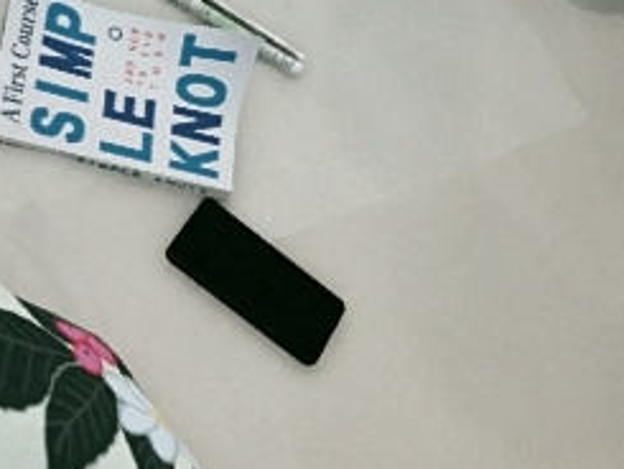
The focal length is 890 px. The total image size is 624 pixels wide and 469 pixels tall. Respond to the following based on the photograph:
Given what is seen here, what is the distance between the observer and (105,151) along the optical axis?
2.280 feet

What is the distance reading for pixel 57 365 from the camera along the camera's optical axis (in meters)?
0.51

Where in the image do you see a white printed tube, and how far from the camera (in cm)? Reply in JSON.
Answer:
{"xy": [215, 11], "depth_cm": 82.0}

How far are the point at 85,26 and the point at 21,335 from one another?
0.32 meters

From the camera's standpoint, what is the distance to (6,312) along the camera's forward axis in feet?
1.65

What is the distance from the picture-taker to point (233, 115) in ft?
2.50

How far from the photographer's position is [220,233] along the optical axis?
28.44 inches

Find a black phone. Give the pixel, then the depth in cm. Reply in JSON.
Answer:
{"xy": [238, 261], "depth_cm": 71.9}

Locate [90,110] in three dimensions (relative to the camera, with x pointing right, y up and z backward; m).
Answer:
(-0.178, 0.099, -0.704)

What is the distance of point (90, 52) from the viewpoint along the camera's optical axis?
2.376 ft

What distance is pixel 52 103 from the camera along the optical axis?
2.262 feet

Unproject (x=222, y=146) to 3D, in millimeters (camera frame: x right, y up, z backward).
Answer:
(-76, 74, -752)

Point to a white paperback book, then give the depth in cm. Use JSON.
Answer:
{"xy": [143, 72], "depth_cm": 74.0}

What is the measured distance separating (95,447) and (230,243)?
250 mm

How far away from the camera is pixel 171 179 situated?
718 millimetres
